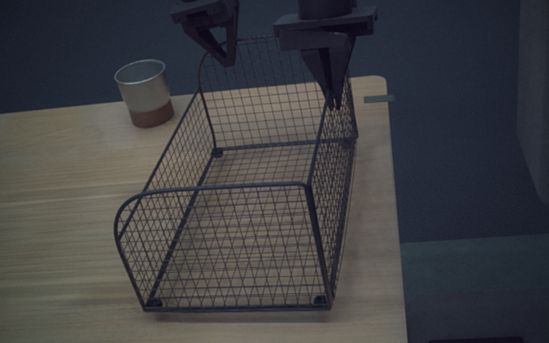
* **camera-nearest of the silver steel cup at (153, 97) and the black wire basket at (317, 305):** The black wire basket.
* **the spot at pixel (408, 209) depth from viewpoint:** 1.79 m.
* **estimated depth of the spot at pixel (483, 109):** 2.12 m.
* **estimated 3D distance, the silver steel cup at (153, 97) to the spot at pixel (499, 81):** 1.46 m.
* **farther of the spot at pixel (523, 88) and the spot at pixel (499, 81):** The spot at pixel (499, 81).
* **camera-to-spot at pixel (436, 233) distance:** 1.70 m.
